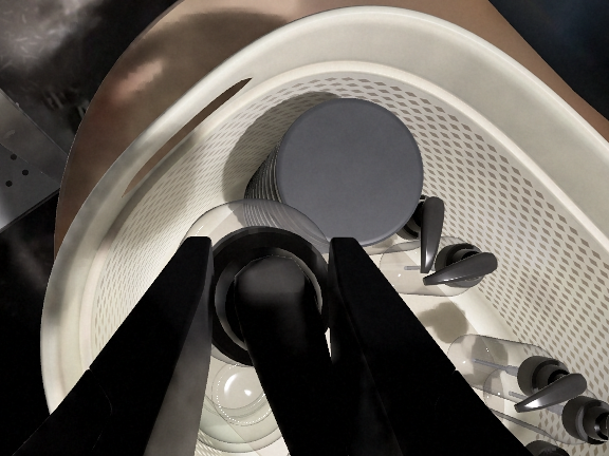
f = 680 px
Query: Which of the spot at (x=196, y=308) or the spot at (x=411, y=178) is the shorter distance from the camera?
Result: spot at (x=196, y=308)
Query: Under 700 mm from the camera, the spot at (x=154, y=109)? Yes or no?
Result: Yes
Query: Distance, the spot at (x=94, y=413) to the spot at (x=345, y=425)? Measure in millimetres. Just the number.
Result: 43
Query: I want to know how far the spot at (x=265, y=365) is from the spot at (x=196, y=308). Measure in millimetres. Just the number.
Result: 17
Query: How far from the camera would you say the spot at (x=94, y=413) is? Measure in millimetres. Just the number.
Result: 77
Query: I want to know how far the spot at (x=345, y=425) is from the camera. Measure in millimetres. Just the number.
Result: 106
